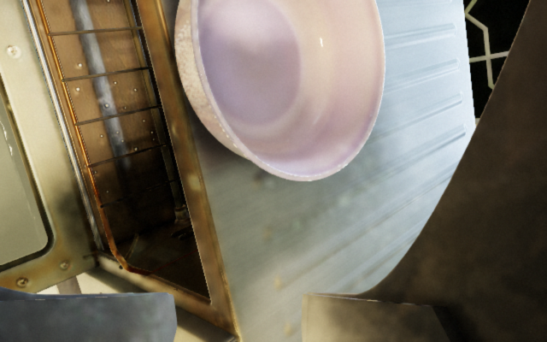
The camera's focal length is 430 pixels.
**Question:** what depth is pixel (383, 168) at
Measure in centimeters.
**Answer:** 29.9 centimeters.

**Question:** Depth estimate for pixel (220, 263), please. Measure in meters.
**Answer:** 0.211 meters.

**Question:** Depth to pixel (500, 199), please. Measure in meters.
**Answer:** 0.023 meters.

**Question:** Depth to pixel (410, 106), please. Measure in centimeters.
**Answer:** 32.1 centimeters.

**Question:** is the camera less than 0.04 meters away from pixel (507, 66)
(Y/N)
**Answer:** Y.

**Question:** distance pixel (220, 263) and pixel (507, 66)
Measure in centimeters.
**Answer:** 19.9 centimeters.

